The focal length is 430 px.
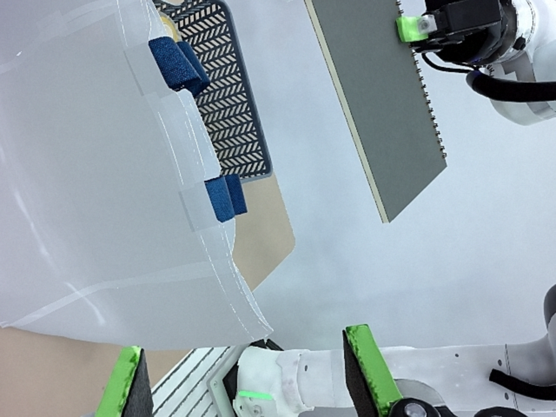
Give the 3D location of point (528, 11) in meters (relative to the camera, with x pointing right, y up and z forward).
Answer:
(0.303, 0.238, 0.522)

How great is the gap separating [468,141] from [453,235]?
431 millimetres

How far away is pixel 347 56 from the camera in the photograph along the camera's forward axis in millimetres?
367

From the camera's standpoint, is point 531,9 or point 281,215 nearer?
point 531,9

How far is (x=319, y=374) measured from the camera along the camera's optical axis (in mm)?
857

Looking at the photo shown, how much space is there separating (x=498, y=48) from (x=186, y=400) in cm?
77.0

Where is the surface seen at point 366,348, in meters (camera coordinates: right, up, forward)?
(0.028, -0.044, 0.136)

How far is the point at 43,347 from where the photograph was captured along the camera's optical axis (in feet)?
1.493

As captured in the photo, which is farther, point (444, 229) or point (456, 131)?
point (444, 229)

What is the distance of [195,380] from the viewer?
33.41 inches

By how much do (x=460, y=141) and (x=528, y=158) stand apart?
271mm

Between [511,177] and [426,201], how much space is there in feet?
1.155

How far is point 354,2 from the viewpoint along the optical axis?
0.380 meters

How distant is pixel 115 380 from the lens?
0.424 ft

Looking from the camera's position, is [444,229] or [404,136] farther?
[444,229]

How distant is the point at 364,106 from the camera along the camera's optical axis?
14.85 inches

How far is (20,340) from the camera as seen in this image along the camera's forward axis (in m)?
0.436
